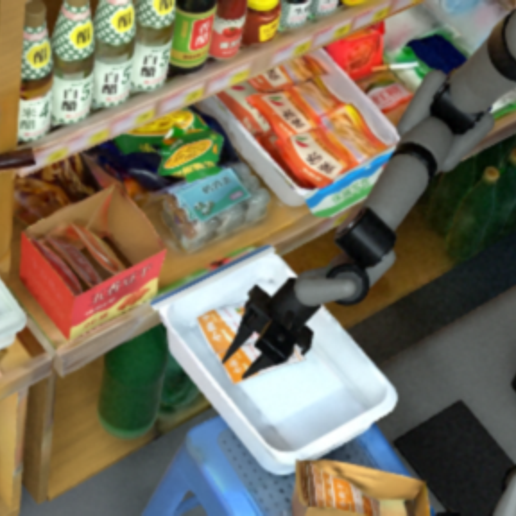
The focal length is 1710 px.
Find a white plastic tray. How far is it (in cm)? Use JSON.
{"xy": [310, 420], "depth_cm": 246.8}
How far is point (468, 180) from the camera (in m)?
3.130
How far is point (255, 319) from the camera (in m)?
2.191
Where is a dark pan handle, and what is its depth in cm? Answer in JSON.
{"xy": [20, 160], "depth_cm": 215.1}
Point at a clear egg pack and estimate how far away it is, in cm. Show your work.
Pixel: (208, 208)
Edge pixels: (170, 228), (259, 185)
Size in the image = √((259 − 170)² + (228 − 185)²) = 99 px
Physical size ≈ 15.1 cm
Distance from the camera = focal length × physical size ÷ size in the image = 1710 × 15.1 ÷ 99 = 260.8 cm
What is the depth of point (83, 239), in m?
2.409
